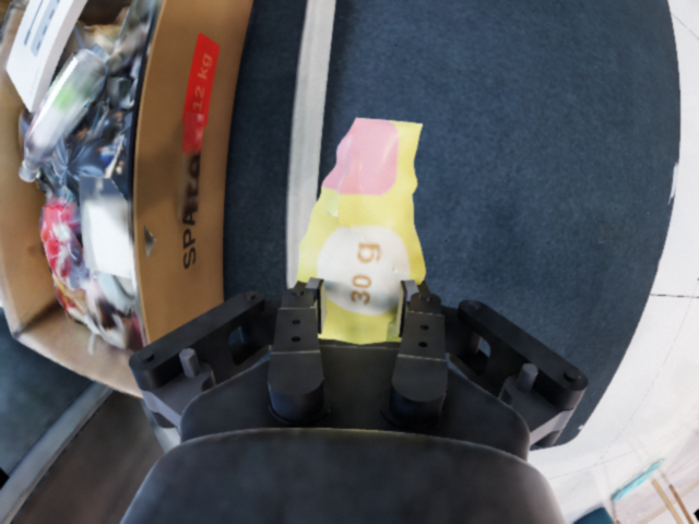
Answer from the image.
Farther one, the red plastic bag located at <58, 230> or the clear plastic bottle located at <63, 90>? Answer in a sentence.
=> My answer is the red plastic bag.
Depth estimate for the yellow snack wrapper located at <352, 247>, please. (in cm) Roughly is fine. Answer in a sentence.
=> That's 13 centimetres.
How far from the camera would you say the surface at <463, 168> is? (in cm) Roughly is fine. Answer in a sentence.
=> The camera is 35 centimetres from the surface at <463, 168>.
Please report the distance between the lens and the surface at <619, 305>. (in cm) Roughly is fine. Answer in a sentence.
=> Its depth is about 40 centimetres.
